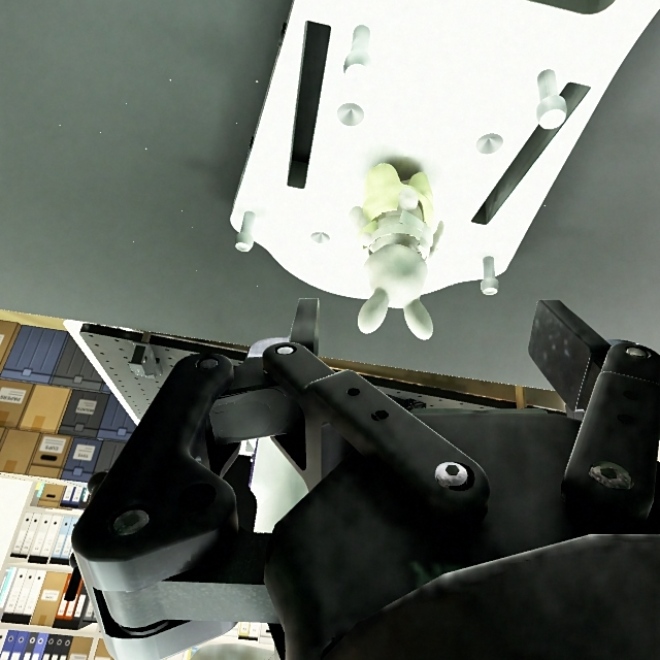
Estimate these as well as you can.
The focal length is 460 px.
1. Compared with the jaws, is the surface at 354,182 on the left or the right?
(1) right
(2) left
2
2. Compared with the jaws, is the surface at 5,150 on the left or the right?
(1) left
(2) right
1
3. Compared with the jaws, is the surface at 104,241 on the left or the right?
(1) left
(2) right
1
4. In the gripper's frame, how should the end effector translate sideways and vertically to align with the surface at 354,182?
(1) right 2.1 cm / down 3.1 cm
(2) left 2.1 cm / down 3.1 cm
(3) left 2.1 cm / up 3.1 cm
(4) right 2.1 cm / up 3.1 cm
3
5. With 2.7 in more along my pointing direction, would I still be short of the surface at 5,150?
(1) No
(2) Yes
2
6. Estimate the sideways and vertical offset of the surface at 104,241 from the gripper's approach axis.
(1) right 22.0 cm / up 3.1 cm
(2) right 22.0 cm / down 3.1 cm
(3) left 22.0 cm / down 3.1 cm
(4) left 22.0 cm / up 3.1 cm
3
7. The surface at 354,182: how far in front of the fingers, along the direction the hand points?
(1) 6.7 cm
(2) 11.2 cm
2
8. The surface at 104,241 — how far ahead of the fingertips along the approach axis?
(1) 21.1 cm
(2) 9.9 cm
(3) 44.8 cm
1
